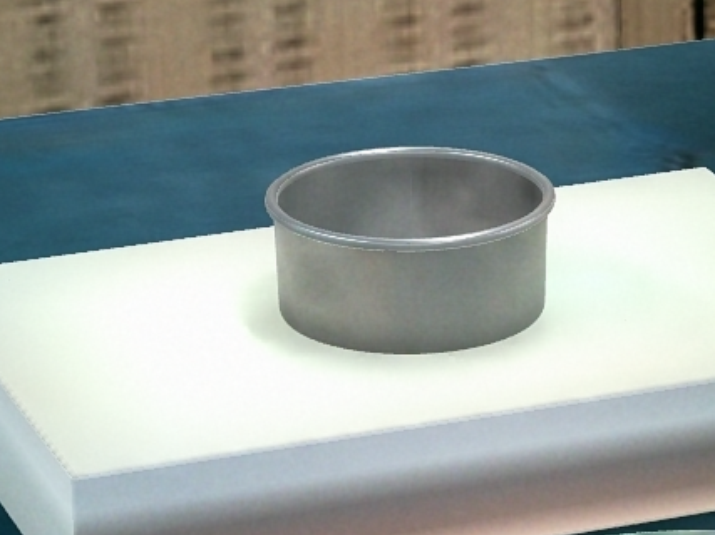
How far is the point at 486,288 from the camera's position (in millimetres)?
714

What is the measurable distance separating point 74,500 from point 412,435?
58 mm

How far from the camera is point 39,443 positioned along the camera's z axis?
686mm

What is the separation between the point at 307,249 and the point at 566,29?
0.76 meters

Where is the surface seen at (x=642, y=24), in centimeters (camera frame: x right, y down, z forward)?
(10.0, -8.5, 146.6)

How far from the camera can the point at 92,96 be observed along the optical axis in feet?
4.76

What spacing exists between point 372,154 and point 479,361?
57 millimetres

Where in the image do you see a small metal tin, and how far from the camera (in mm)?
(339, 216), 751 mm

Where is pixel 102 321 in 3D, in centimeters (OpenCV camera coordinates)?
(-4.5, 1.0, 73.3)

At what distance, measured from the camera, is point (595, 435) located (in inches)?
27.49

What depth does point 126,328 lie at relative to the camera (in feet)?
2.39

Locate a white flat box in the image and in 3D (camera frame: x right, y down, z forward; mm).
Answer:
(59,356), at (-51, 15, 717)

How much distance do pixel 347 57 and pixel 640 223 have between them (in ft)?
2.26

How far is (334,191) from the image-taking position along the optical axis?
749mm

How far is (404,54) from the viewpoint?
1.46 m

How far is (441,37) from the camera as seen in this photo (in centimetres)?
146.1

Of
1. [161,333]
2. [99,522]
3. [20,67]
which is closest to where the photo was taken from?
[99,522]

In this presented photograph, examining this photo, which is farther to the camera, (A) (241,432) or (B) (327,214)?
(B) (327,214)

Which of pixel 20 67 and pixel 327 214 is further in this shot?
pixel 20 67
